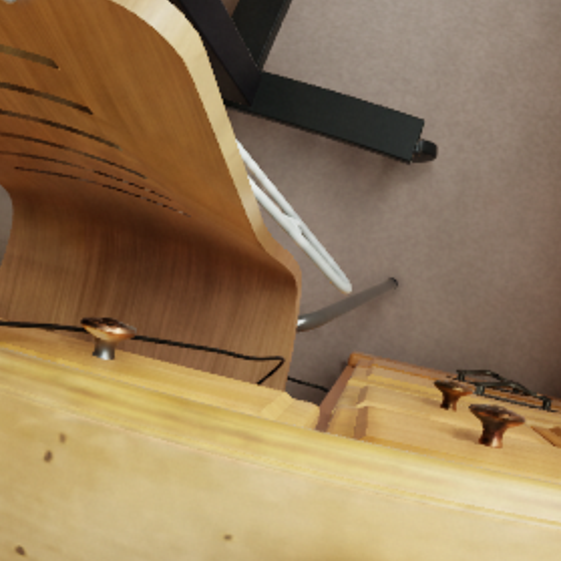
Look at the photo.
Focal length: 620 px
how far away is pixel 389,427 from the camera in this shot -> Around 12.6in.
Could you check which is nearer to the camera, pixel 188,89 or the white coat hanger located at 316,256? -> Pixel 188,89.
Find the real distance, not the image one, between pixel 115,330 and the white coat hanger located at 316,256. -> Around 4.9in.
Tell me the distance from the viewpoint to pixel 19,457. -> Around 9.9in.
In three-dimensional space, how far apart are pixel 541,521 and pixel 328,527? -> Around 3.4in.
Pixel 328,527 is how far from the camera? -> Around 8.9in.
